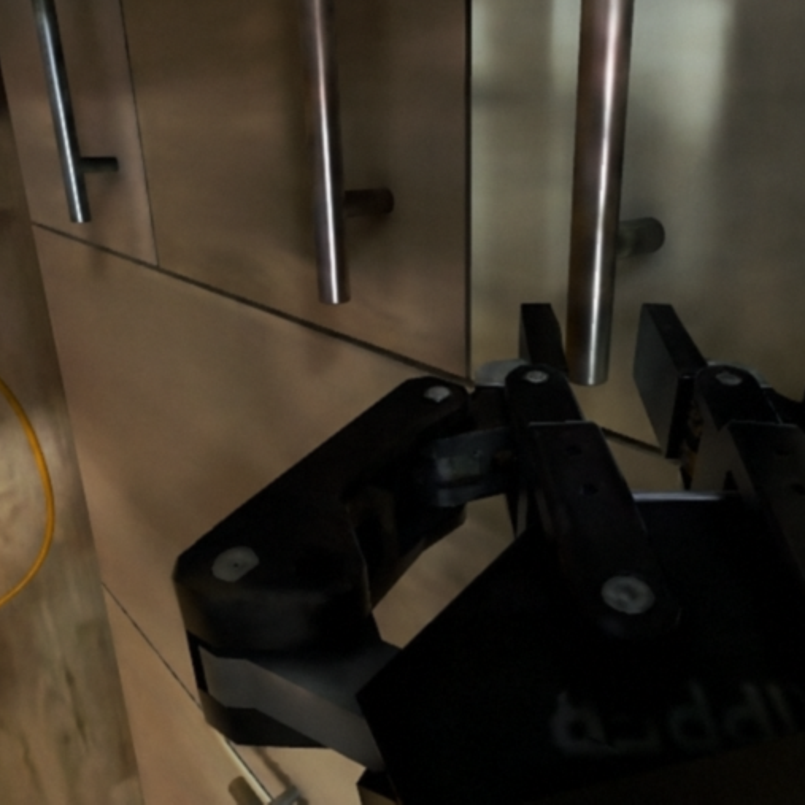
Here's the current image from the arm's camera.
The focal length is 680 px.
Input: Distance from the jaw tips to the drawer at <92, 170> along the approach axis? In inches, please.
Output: 12 in
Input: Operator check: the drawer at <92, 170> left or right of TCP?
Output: left
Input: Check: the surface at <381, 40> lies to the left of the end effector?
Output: yes
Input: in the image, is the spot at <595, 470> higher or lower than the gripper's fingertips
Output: lower
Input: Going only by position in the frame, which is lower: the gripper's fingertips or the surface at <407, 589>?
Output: the surface at <407, 589>
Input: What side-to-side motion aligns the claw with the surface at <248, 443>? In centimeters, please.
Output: left: 17 cm
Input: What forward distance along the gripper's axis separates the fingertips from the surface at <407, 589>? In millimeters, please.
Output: 86 mm
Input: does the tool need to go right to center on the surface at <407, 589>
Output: no
